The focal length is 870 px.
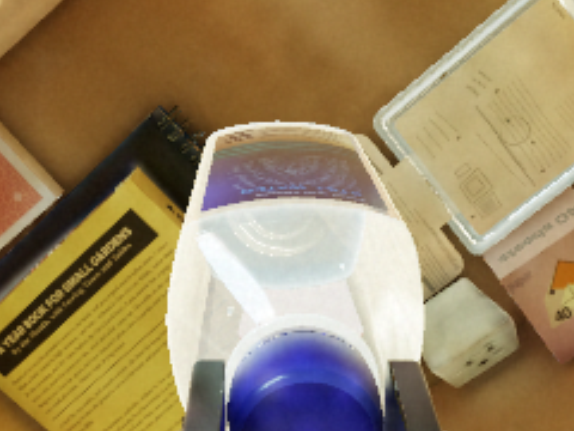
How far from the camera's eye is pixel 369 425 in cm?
16.1

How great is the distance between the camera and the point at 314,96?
1.581 ft

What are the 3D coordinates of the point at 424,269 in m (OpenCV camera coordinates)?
(0.076, 0.030, 0.485)

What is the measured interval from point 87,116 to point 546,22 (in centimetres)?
24.6

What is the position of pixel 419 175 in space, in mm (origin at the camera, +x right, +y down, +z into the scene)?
(71, -20, 472)

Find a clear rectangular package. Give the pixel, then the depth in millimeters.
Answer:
(486, 178), 474 millimeters

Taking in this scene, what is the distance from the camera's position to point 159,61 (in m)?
0.474

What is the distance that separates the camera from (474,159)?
47.1 cm

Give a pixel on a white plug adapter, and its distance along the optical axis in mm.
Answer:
(467,314), 466 mm

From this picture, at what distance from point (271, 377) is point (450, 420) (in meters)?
0.355

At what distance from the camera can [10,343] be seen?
466 millimetres

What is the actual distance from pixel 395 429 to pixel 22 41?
374mm

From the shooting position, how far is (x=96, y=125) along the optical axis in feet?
1.581

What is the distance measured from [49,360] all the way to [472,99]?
0.267 meters

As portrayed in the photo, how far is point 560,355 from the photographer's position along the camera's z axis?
45.8 centimetres

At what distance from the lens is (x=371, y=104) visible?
48.4 cm

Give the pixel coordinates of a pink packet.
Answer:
(539, 269)
